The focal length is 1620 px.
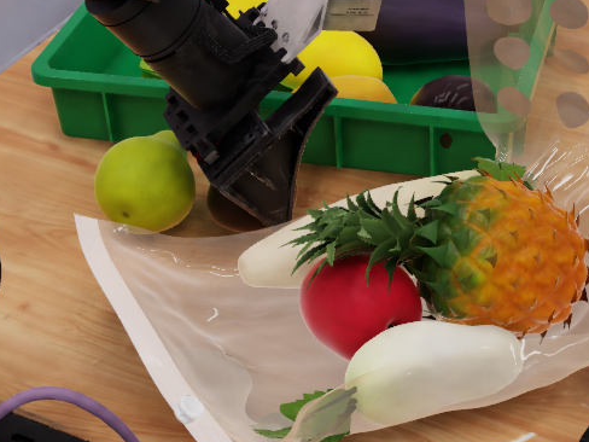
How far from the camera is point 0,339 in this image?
3.421 ft

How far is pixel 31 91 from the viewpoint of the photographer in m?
1.30

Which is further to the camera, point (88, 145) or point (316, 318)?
point (88, 145)

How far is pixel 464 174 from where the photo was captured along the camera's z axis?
106.4 cm

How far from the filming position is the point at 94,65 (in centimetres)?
129.7

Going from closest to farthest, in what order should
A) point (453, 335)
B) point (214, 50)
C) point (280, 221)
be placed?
point (453, 335)
point (214, 50)
point (280, 221)

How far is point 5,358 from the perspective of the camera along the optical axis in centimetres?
102.7

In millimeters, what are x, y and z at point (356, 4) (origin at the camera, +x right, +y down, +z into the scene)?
(39, -137, 1025)

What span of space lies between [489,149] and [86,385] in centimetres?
33.6

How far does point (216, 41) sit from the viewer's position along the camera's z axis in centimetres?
101.0

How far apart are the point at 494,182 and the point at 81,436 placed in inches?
11.40

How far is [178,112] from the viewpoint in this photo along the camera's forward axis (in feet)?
3.48

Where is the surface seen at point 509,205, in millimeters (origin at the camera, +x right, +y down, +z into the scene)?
(127, -9, 956)

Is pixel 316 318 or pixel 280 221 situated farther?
pixel 280 221

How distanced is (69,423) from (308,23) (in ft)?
0.94

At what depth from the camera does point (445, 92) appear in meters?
1.14

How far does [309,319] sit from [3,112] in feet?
1.33
